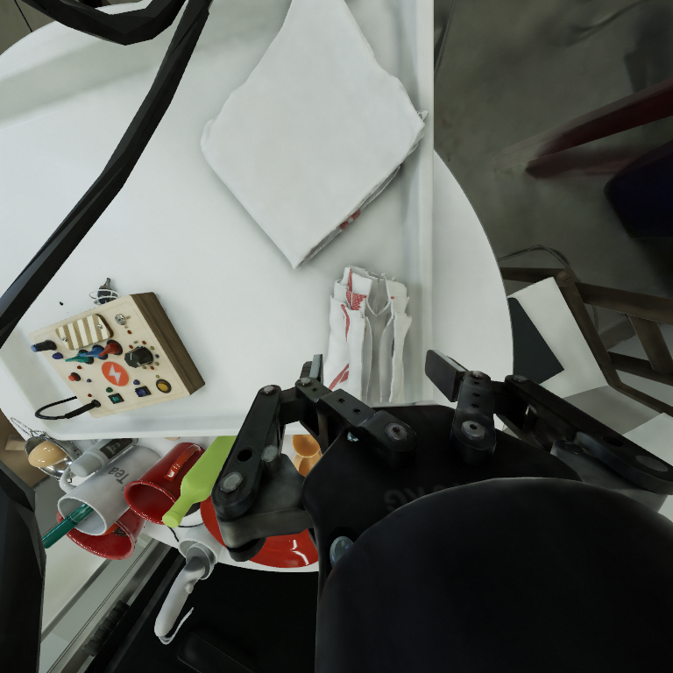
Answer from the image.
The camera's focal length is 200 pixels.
the wooden button board @ 139,362 offset from gripper (L/R): Left by 27.9 cm.
the folded white towel @ 291,109 side relative to gripper (left/right): Left.
jaw alignment to point 54,167: Left by 36.1 cm; up by 18.2 cm.
the wooden button board @ 139,362 vert. offset from the tool axis, wrist cam: Down by 4.5 cm.
fingertips to the folded white towel @ 291,109 along approach axis: 8.7 cm.
point 407,77 left-right offset from the jaws: Right by 3.4 cm.
